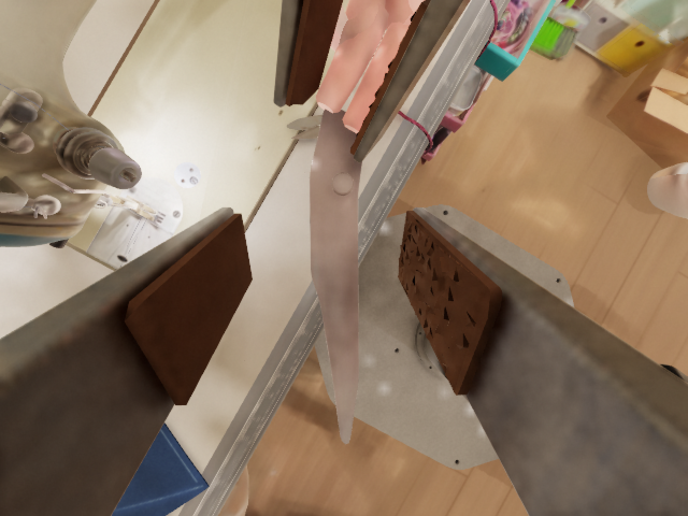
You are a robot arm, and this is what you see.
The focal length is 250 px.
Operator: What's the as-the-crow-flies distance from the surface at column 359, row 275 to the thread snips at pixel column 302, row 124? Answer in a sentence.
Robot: The real-world distance between the surface at column 359, row 275 and the thread snips at pixel column 302, row 124 is approximately 16.3 inches.
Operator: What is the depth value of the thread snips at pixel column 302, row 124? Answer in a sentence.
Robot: In this image, the depth of the thread snips at pixel column 302, row 124 is roughly 9.7 inches.
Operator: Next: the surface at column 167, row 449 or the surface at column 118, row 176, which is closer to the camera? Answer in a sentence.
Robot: Of the two, the surface at column 167, row 449 and the surface at column 118, row 176, the one nearest the camera is the surface at column 118, row 176.
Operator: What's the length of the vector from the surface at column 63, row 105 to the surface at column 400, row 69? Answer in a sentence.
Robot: Between the surface at column 63, row 105 and the surface at column 400, row 69, the distance is 5.8 inches.
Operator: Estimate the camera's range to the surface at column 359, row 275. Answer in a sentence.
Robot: The z-distance from the camera to the surface at column 359, row 275 is 24.2 inches.
